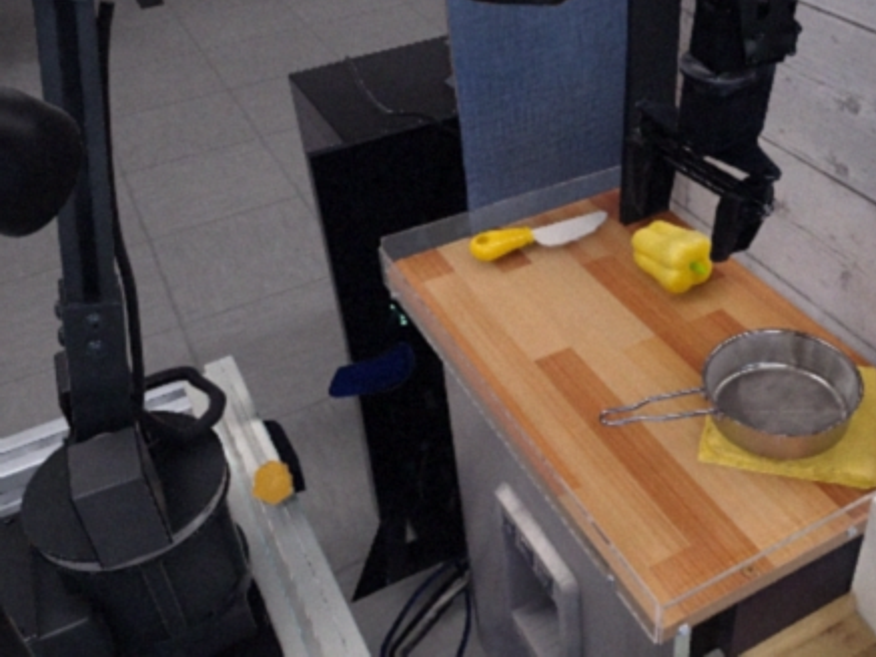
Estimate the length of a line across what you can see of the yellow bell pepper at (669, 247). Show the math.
Actual size ≈ 6.0 cm
Edges: (648, 226), (703, 281)
Size in pixels = √((703 - 648)² + (281 - 226)²) = 78 px
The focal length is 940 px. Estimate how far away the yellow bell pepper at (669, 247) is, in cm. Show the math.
Depth = focal length · actual size / size in pixels = 940 · 6.0 / 78 = 72.3 cm
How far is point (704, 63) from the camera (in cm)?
48.4
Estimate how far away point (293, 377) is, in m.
1.461
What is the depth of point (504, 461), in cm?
72.6
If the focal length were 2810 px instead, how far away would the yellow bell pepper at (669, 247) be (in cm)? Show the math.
Depth = focal length · actual size / size in pixels = 2810 · 6.0 / 78 = 216.2 cm
